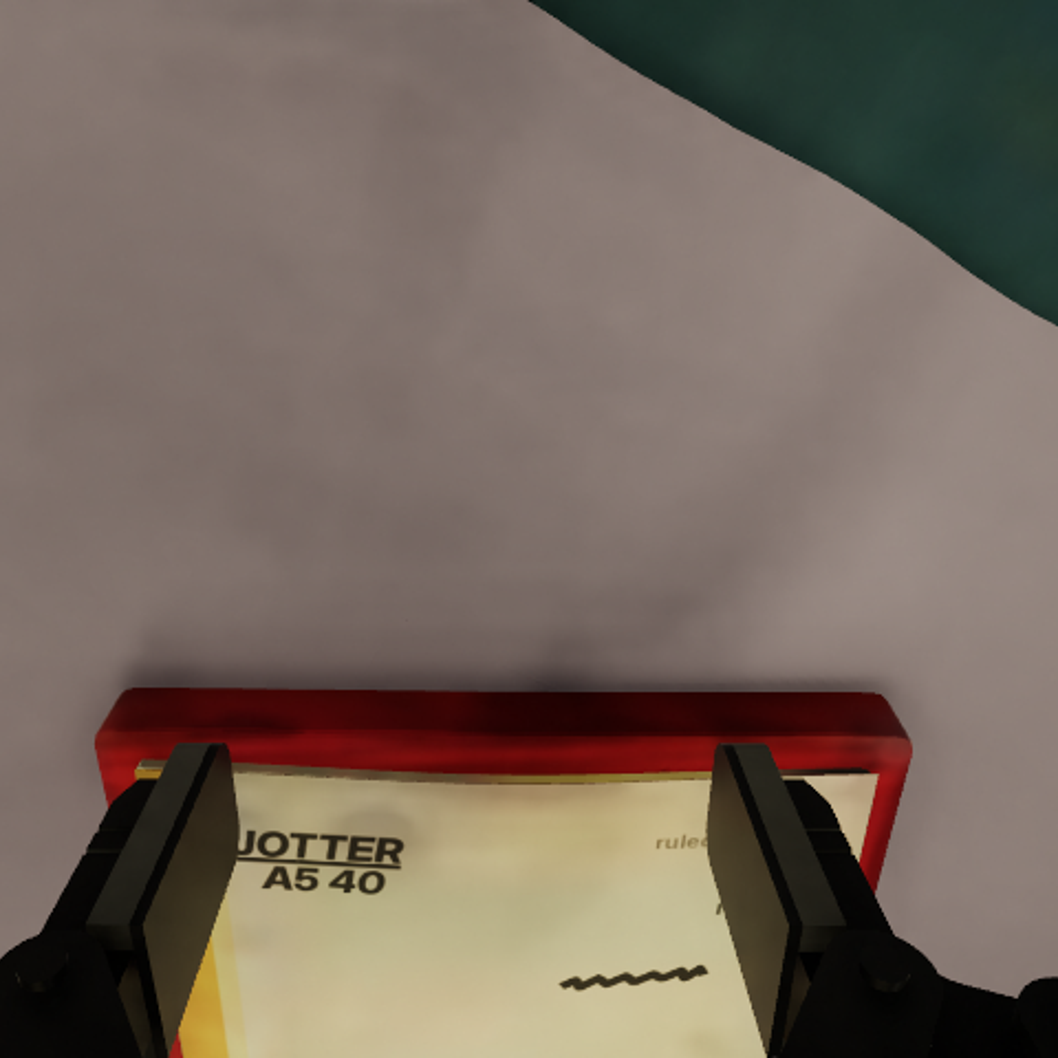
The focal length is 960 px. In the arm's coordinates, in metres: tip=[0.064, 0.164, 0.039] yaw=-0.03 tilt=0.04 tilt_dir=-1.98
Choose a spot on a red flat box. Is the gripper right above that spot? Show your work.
Red flat box: pixel (810, 726)
Spot straight below the gripper: (480, 616)
Error right in the image ≈ 0.066 m
Error up in the image ≈ -0.017 m
Image right, in the arm's axes = (cos(yaw), sin(yaw)) = (cos(-0.03), sin(-0.03)) = (1.000, -0.030)
Image up, in the arm's axes = (-sin(yaw), cos(yaw)) = (0.030, 1.000)
Move = error right × image right + error up × image up = 0.066 × (1.000, -0.030) + (-0.017) × (0.030, 1.000) = (0.065, -0.019) m
New position = tip + move = (0.064, 0.164) + (0.065, -0.019) = (0.129, 0.145) m
Length of the move = √(0.065² + (-0.019)²) = 0.068 m
Lined up (within 0.02 m)? 0.068 ≥ 0.02, so no
